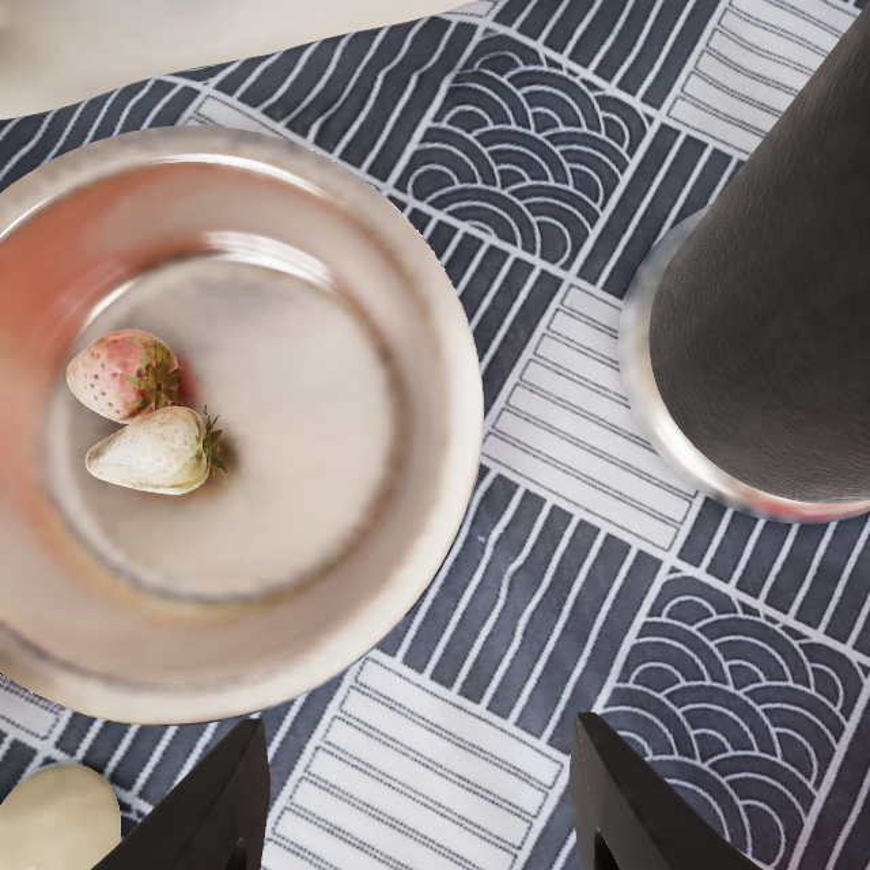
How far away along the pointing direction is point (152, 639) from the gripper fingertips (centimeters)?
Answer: 10.7
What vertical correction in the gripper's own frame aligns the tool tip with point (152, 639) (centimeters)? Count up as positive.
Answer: -6.4
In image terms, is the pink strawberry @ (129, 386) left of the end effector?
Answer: Yes
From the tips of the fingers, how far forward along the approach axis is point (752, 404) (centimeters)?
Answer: 10.1
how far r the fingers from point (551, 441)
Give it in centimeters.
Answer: 16.4
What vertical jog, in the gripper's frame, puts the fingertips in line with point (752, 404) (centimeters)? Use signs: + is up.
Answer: 1.5
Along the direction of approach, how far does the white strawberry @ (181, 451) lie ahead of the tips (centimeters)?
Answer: 12.9
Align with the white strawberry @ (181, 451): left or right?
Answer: left
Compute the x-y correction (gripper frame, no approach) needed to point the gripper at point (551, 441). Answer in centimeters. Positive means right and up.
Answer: [4.7, -1.9]
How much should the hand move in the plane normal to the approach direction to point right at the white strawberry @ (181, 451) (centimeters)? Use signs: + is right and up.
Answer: [-7.4, -1.0]
